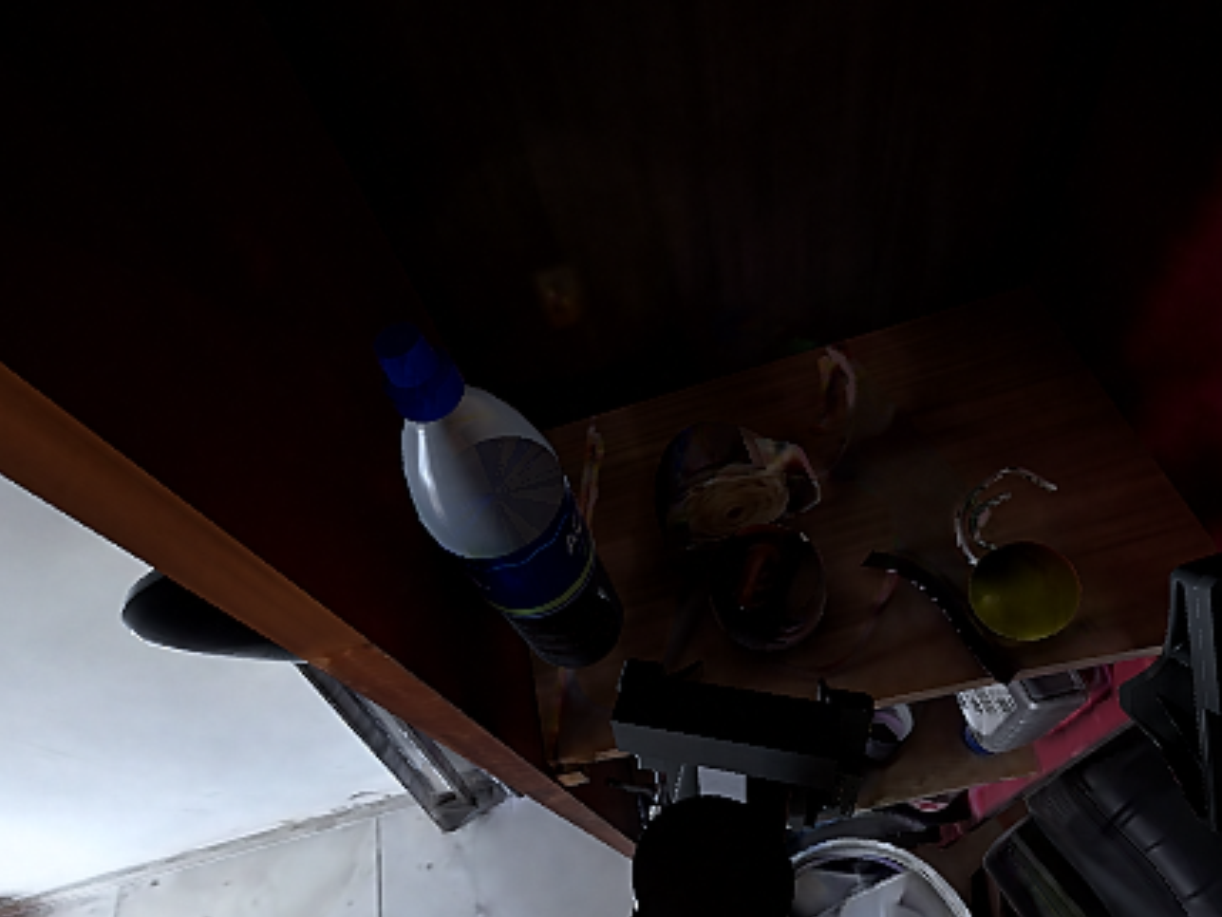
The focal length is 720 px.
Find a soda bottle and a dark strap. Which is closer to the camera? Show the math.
Soda bottle: pixel (508, 553), depth ≈ 35.7 cm
Dark strap: pixel (921, 582), depth ≈ 49.5 cm
Depths: 35.7 < 49.5
Closer to the camera: soda bottle
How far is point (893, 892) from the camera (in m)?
0.98
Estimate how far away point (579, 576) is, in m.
0.41
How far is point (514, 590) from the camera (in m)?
0.39
